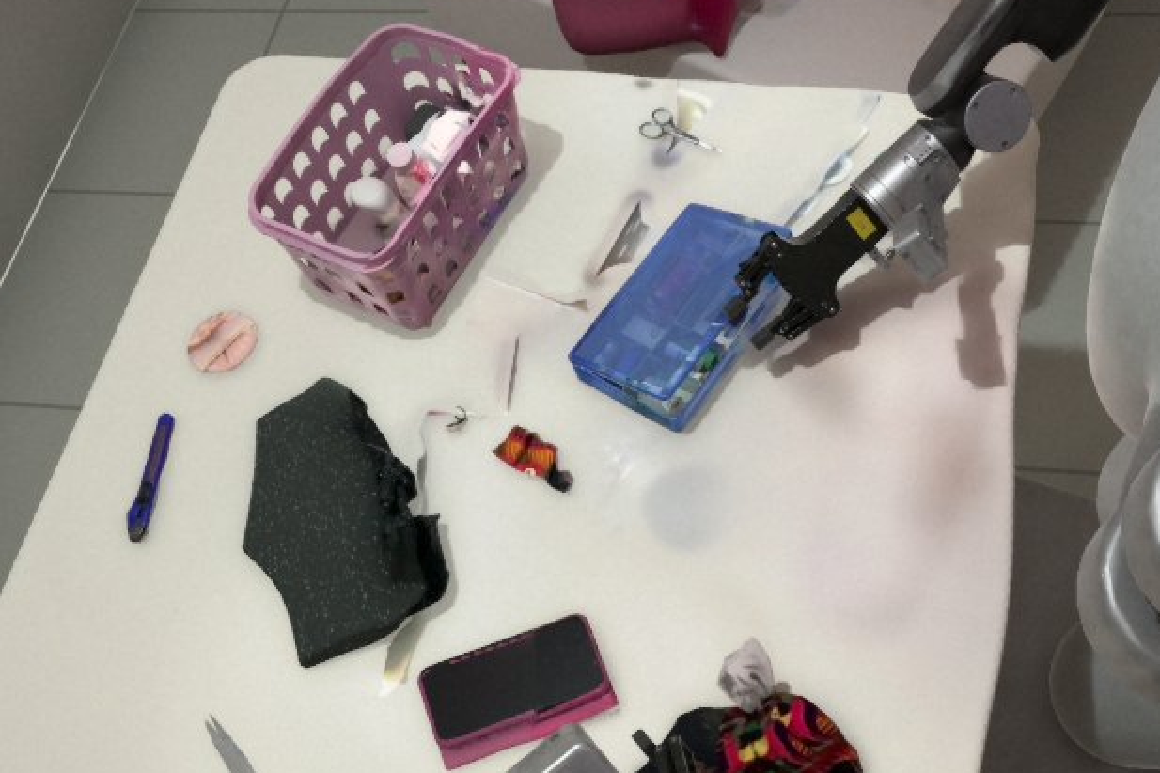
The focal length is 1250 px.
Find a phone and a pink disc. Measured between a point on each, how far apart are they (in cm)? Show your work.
Phone: at (540, 666), depth ~ 102.8 cm
Pink disc: at (232, 341), depth ~ 121.8 cm
Gap across the image ~ 43.5 cm
Depth gap = 121.8 - 102.8 = 19.0 cm
Distance = sqrt(gap across the image**2 + depth gap**2) = sqrt(43.5**2 + 19.0**2) = 47.5 cm
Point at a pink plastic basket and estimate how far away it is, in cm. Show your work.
Location: (393, 115)
Edge pixels: (317, 289), (479, 47)
Size in the image = sqrt((479 - 317)**2 + (289 - 47)**2) = 291 px
True size ~ 27.5 cm
Depth = focal length * true size / size in the image = 1250 * 27.5 / 291 = 118.1 cm
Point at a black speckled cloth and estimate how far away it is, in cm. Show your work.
Location: (361, 563)
Edge pixels: (252, 558), (415, 476)
Size in the image = sqrt((415 - 252)**2 + (558 - 476)**2) = 182 px
True size ~ 16.1 cm
Depth = focal length * true size / size in the image = 1250 * 16.1 / 182 = 110.6 cm
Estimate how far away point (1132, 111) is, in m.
2.135
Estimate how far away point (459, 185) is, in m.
1.143
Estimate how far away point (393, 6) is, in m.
2.466
